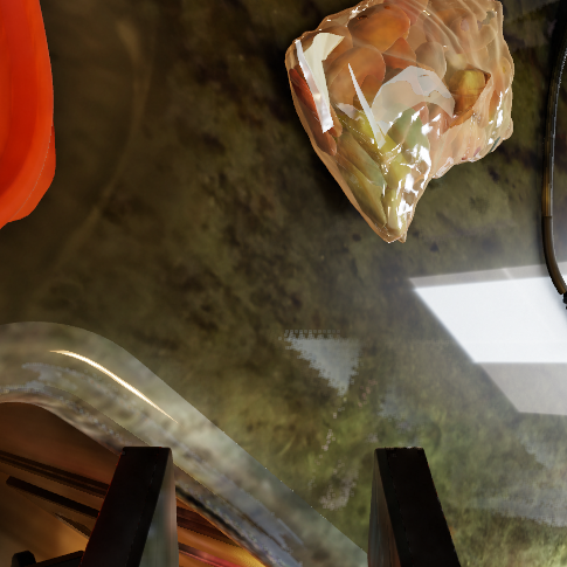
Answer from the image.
(1) Compared with the spot at pixel (450,344), is the spot at pixel (243,281) closer to the camera?
Solution: Yes.
(2) I want to know how far the clear packet @ (378,110) is from the camera.
Solution: 9.6 inches.
(3) How far does the spot at pixel (21,320) lie from the point of view of this shot?
Solution: 8.0 inches.
(4) Roughly how far is the spot at pixel (388,481) from the clear packet @ (378,110) in the actual scene?
Solution: 6.6 inches.
(5) Compared with the spot at pixel (6,496), is the spot at pixel (388,481) closer to the camera?
Solution: Yes.
(6) What distance separates the spot at pixel (99,180) from the camera?
Solution: 8.7 inches.
(7) What's the straight distance from the spot at pixel (450,344) over to the spot at pixel (401,461)?
Solution: 8.5 inches.
